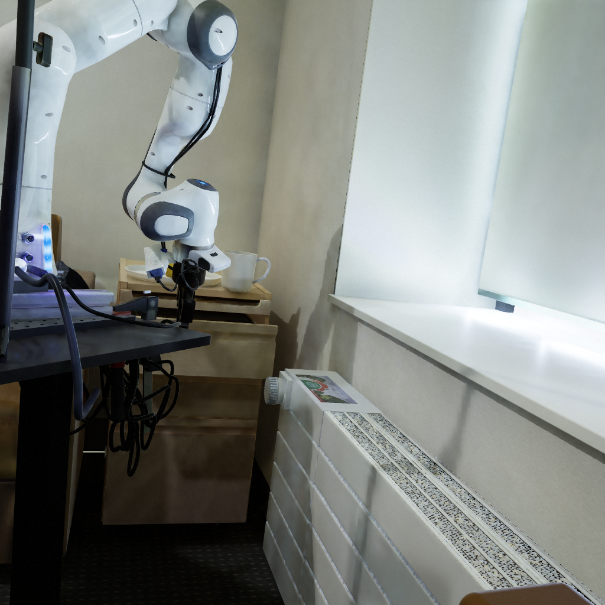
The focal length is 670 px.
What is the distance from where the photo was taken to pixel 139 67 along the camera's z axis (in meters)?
2.307

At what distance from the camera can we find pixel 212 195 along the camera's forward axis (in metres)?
1.427

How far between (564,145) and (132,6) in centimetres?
89.9

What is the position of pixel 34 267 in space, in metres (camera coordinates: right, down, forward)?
(-0.407, -0.053, 1.024)

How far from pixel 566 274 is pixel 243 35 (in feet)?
5.040

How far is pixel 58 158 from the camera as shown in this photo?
2287 millimetres

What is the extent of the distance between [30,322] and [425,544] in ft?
2.110

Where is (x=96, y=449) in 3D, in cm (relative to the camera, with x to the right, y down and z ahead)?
(-76.0, 54.0, 247.9)

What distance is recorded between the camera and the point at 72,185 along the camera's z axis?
2313mm

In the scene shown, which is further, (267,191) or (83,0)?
(267,191)

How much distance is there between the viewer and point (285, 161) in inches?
86.77

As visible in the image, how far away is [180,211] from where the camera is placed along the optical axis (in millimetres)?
1393

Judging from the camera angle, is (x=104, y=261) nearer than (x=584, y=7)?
No

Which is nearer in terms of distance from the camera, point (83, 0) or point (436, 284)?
point (83, 0)

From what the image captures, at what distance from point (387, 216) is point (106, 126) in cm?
118.9

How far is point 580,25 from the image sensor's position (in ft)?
4.595

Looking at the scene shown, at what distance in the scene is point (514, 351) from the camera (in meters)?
1.130

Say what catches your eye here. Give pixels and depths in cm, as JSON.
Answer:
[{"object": "white cup", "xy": [245, 262], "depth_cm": 173.9}, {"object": "black cord", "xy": [110, 316], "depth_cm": 102.6}]
